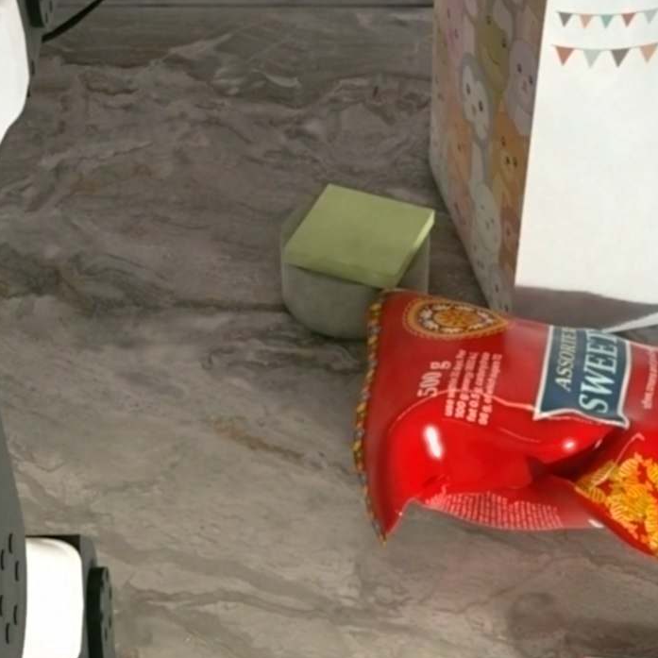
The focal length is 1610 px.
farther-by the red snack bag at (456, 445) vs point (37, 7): 29 cm
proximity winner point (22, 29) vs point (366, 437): point (22, 29)
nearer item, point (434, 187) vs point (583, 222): point (583, 222)
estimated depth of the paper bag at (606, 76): 93 cm
